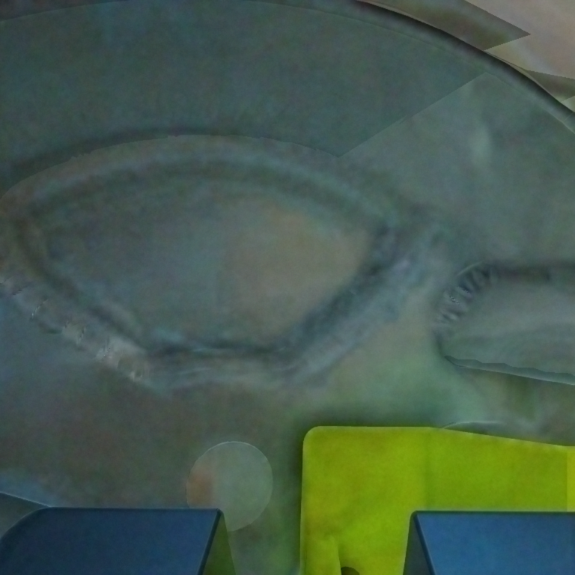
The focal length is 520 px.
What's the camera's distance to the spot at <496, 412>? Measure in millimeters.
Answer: I'd estimate 179 mm.
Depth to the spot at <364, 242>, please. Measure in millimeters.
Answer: The camera is 180 mm from the spot at <364, 242>.
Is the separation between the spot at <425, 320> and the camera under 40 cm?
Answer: yep
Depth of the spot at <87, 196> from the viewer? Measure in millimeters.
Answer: Around 154 mm.
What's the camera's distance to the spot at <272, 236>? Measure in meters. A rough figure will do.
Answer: Its depth is about 0.17 m.
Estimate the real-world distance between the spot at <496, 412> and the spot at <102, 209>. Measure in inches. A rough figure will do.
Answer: approx 6 in
